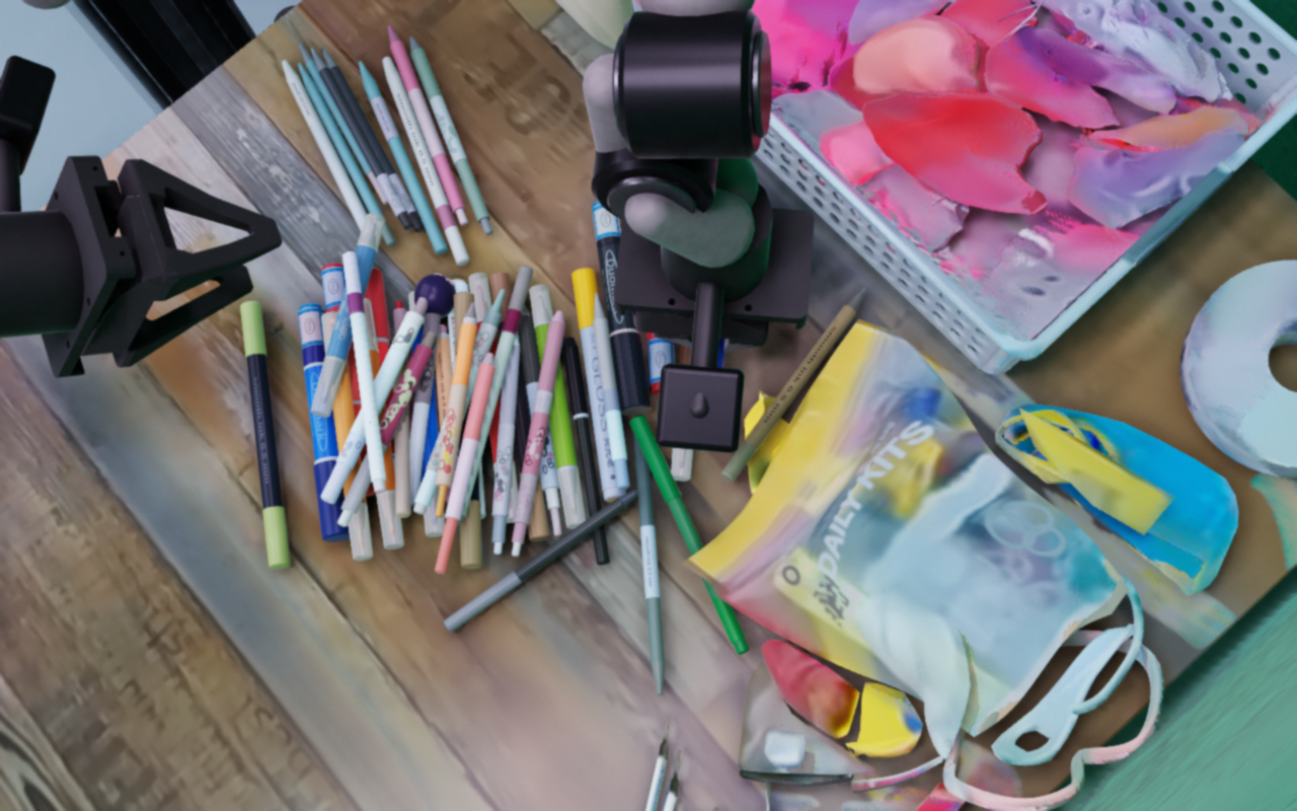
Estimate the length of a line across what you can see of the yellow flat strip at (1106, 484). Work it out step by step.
Actual size ~ 8.4 cm
Opposite edges: (1031, 440), (1160, 516)
Size in pixels = sqrt((1160 - 1031)**2 + (516 - 440)**2) = 150 px
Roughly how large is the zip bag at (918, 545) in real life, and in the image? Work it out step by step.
Actual size ~ 19.3 cm
Opposite edges: (779, 445), (1059, 647)
Size in pixels = sqrt((1059 - 779)**2 + (647 - 445)**2) = 345 px
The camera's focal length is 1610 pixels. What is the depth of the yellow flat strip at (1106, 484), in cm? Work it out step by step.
Depth = focal length * actual size / size in pixels = 1610 * 8.4 / 150 = 90.2 cm
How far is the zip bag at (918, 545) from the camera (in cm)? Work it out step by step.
Depth = focal length * actual size / size in pixels = 1610 * 19.3 / 345 = 90.1 cm
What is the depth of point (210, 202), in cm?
77.8
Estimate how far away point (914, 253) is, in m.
0.876
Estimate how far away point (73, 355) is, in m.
0.766
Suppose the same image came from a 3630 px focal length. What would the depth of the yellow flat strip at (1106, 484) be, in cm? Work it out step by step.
Depth = focal length * actual size / size in pixels = 3630 * 8.4 / 150 = 203.3 cm
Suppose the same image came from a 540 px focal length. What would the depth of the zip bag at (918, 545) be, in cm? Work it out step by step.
Depth = focal length * actual size / size in pixels = 540 * 19.3 / 345 = 30.2 cm
